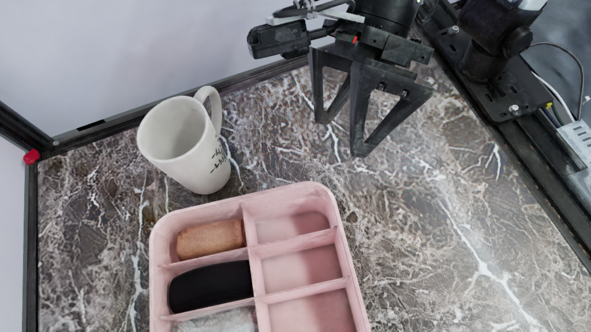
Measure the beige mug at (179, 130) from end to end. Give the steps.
Physical span ≈ 13.3 cm
Endpoints: (175, 96), (188, 189)
Span in the image = √((188 - 175)² + (189 - 96)²) = 94 px
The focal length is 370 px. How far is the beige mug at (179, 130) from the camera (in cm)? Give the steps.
Distance from the camera = focal length × physical span / span in the image = 370 × 13.3 / 94 = 52.4 cm
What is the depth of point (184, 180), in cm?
49.7
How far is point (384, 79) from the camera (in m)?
0.270
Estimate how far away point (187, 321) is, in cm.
43.4
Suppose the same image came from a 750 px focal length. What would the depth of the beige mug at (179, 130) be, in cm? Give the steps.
Distance from the camera = focal length × physical span / span in the image = 750 × 13.3 / 94 = 106.1 cm
